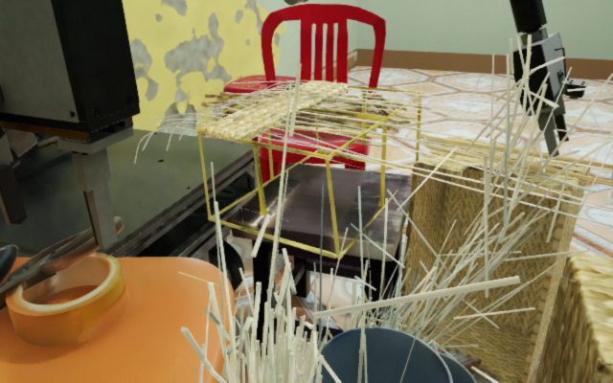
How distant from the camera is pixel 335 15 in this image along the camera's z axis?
1.429 m

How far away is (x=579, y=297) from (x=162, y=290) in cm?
43.3

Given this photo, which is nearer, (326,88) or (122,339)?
(122,339)

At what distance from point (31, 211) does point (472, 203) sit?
81.5 cm

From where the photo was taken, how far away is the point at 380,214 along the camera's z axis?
0.849 metres

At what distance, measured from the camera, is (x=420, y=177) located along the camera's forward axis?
87.9 cm

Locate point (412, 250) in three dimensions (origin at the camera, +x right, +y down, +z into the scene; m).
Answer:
(0.206, 0.115, 0.949)

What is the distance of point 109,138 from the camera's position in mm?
295

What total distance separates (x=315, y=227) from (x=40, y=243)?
1.354 feet

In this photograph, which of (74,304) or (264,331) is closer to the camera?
(264,331)

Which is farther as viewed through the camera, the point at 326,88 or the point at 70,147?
the point at 326,88

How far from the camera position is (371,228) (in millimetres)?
807

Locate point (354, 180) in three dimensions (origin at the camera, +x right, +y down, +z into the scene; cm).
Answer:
(9.8, -2.2, 98.3)

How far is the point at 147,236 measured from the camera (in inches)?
30.41

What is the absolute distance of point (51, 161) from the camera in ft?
3.166

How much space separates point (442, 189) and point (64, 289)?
2.480 feet

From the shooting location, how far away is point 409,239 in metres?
0.919
